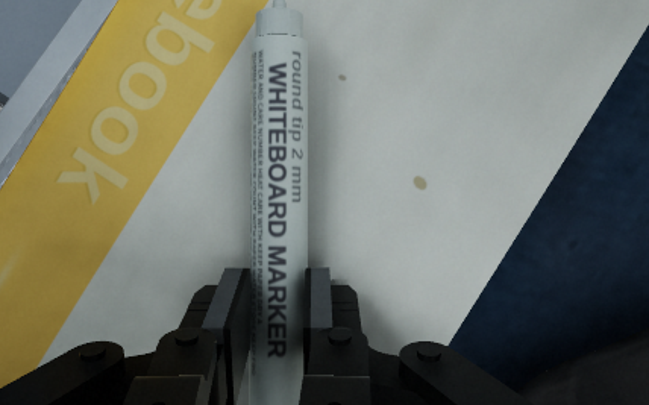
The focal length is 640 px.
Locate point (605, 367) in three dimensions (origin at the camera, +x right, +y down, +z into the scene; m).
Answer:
(0.081, 0.048, 0.184)

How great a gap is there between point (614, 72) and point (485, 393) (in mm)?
101

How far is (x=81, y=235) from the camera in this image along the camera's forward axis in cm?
20.6

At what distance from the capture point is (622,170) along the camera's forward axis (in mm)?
218

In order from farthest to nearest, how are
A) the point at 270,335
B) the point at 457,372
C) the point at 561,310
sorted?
the point at 561,310, the point at 270,335, the point at 457,372

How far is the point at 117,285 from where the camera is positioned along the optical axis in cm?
20.3

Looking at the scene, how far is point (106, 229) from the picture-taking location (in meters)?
0.206

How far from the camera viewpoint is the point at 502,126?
178 mm

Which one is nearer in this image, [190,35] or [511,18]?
[511,18]

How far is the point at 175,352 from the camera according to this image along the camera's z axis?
132 millimetres

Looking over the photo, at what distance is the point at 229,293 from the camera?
160mm

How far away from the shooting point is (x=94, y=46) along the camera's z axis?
0.211 meters

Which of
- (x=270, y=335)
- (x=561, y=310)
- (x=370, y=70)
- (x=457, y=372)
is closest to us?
(x=457, y=372)

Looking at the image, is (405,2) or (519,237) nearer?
(405,2)

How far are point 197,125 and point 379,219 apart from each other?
67 millimetres

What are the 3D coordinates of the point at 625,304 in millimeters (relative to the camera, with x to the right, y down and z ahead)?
(102, 35, 218)

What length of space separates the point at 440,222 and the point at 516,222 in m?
0.020

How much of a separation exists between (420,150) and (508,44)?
0.126ft

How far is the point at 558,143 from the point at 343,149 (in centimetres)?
6.0

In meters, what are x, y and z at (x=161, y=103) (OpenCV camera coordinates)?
(-0.052, -0.032, 0.207)

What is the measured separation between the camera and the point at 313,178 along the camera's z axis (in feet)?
0.629

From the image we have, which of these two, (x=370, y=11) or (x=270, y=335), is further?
(x=370, y=11)

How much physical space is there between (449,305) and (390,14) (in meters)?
0.089
